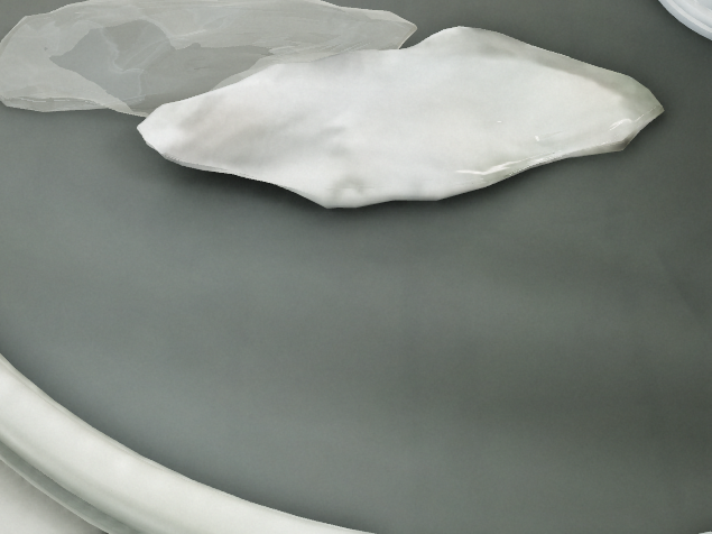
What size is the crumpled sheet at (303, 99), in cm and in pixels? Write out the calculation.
Actual span: about 19.8 cm
Edges: (0, 43), (595, 153)
Span in pixels = sqrt((595 - 0)^2 + (153 - 43)^2) = 605 px
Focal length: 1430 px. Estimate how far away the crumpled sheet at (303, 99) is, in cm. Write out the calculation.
Depth = focal length * actual span / span in pixels = 1430 * 19.8 / 605 = 46.8 cm
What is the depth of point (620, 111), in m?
0.44
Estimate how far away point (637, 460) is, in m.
0.37
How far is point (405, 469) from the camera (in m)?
0.38
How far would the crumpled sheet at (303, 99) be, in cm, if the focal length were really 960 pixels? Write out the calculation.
Depth = focal length * actual span / span in pixels = 960 * 19.8 / 605 = 31.4 cm
